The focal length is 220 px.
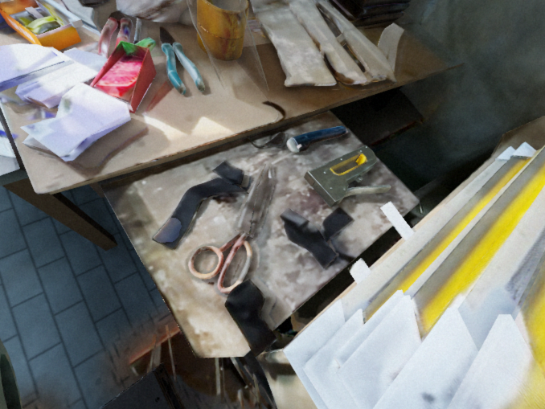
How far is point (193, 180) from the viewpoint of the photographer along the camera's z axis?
1.094ft

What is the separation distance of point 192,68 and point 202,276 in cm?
35.3

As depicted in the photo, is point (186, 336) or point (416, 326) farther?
point (186, 336)

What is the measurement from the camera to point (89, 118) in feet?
0.956

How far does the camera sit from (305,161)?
406mm

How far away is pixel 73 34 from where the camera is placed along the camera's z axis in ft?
1.200

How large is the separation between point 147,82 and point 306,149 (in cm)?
28.8

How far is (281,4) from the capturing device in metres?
0.583

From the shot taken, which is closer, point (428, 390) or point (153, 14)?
point (428, 390)

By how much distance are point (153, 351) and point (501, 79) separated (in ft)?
4.980

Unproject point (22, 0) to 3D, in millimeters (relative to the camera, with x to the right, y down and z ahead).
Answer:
(-398, -323, 357)

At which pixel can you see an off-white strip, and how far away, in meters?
[302, 2], 0.598 meters

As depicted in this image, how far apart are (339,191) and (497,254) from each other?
23.9 cm

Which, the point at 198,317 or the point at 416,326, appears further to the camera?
the point at 198,317

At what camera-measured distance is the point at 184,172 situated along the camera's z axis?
33.6cm

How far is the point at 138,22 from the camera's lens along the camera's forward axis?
0.424 metres

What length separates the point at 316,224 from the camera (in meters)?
0.351

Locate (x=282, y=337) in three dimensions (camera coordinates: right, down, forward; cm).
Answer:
(1.8, 25.7, 41.6)
